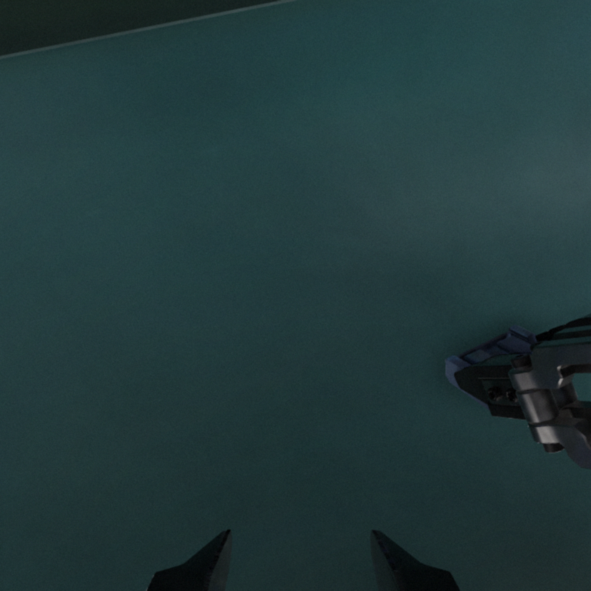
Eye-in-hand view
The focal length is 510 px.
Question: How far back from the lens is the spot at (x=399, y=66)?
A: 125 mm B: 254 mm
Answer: B

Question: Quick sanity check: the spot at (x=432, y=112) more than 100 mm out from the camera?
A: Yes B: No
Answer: A

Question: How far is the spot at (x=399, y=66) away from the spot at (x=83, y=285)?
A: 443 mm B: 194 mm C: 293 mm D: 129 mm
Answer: B

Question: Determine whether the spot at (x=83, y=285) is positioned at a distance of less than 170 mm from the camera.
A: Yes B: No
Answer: B

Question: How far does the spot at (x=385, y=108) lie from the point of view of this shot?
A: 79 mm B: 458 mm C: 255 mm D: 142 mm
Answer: C

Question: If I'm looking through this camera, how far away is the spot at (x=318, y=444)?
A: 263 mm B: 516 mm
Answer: A

